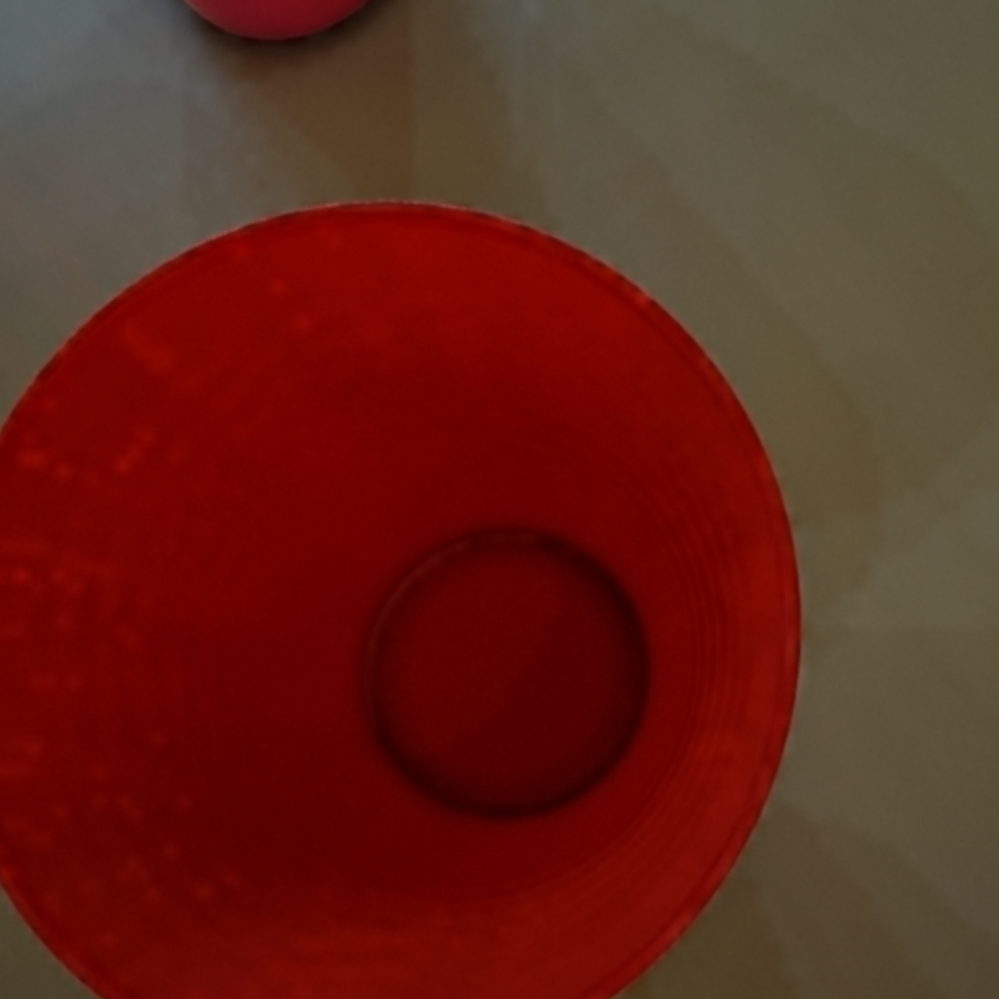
Would a ruler show the red cup at 393,627 as wider than 20 centimeters? Yes or no?
=> No
